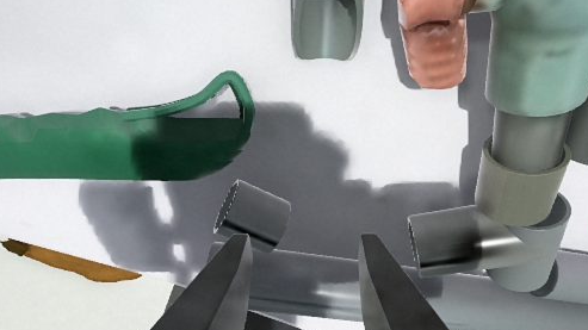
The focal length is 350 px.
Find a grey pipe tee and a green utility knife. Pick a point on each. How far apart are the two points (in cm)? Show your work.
Grey pipe tee: at (477, 236), depth ≈ 16.6 cm
Green utility knife: at (119, 134), depth ≈ 14.1 cm
Gap in the image plane ≈ 16.0 cm
Depth gap = 16.6 - 14.1 = 2.5 cm
Total distance = √(gap in the image plane² + depth gap²) = √(16.0² + 2.5²) = 16.2 cm
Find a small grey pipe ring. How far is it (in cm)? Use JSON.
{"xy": [261, 216], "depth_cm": 16.4}
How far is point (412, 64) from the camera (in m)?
0.125
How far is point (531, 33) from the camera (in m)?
0.102
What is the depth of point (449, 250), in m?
0.168
